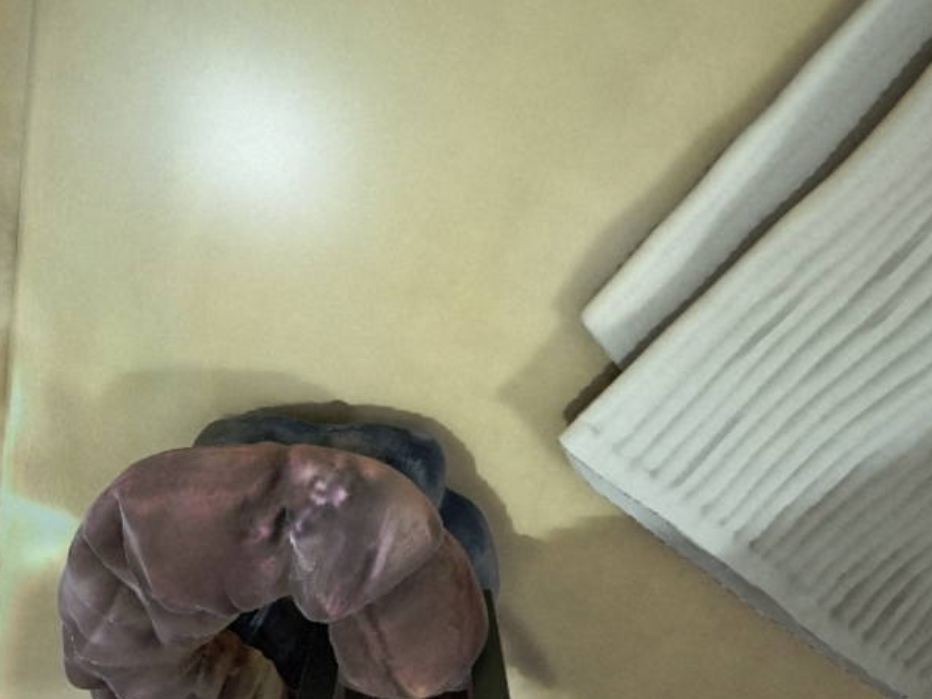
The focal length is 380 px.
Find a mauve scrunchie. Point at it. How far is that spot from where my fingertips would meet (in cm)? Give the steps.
Where the fingertips would meet: at (410, 614), depth ≈ 10.0 cm
Mauve scrunchie: at (207, 544), depth ≈ 6.9 cm
Ahead = object depth - fingertip depth = 6.9 - 10.0 = -3.1 cm
Right of the fingertips ≈ -3.5 cm
Down from the fingertips ≈ -3.7 cm
Distance = sqrt(ahead^2 + right^2 + down^2) = sqrt((-3.1)^2 + (-3.5)^2 + (-3.7)^2) = 6.0 cm
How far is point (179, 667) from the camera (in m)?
0.084
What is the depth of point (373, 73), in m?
0.083
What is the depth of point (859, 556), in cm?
10.2
